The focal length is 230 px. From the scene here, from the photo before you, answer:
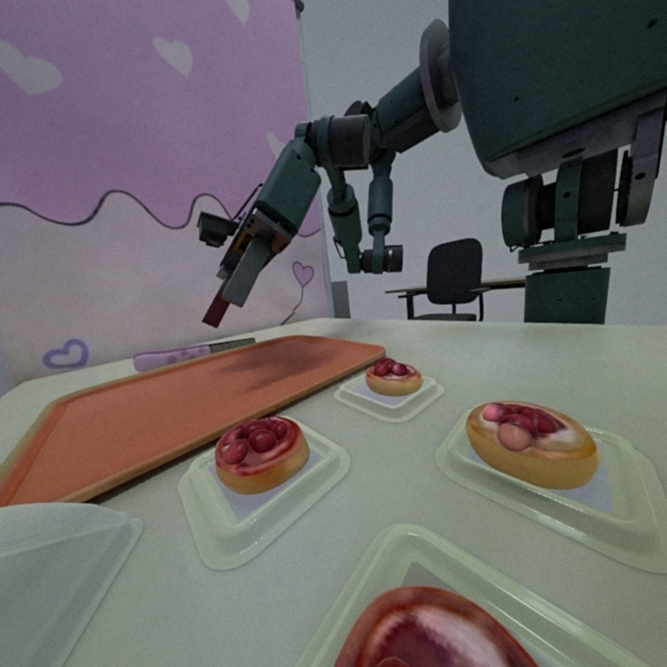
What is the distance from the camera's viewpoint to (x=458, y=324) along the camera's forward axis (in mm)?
408

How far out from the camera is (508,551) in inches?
2.81

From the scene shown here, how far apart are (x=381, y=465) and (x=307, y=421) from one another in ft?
0.203

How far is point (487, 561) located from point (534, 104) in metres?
0.513

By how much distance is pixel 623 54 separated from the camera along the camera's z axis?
0.258m

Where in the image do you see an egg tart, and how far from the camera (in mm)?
[521, 427], 89 mm

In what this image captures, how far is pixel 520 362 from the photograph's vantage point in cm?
21.3

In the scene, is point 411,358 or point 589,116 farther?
point 589,116

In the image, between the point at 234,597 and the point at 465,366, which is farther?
the point at 465,366

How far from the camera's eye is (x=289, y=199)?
0.204m

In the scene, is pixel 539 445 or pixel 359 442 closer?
pixel 539 445

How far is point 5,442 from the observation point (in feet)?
0.577

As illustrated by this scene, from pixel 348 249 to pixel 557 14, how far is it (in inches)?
15.75

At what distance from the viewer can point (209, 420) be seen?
16.3 centimetres

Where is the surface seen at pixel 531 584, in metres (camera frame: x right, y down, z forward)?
(0.055, 0.070, 0.063)

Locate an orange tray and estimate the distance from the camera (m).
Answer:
[120,439], 0.152 m

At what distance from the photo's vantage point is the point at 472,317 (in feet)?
5.850

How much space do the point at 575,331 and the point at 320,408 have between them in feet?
1.121

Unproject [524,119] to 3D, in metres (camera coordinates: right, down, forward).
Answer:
(0.273, -0.307, 0.326)
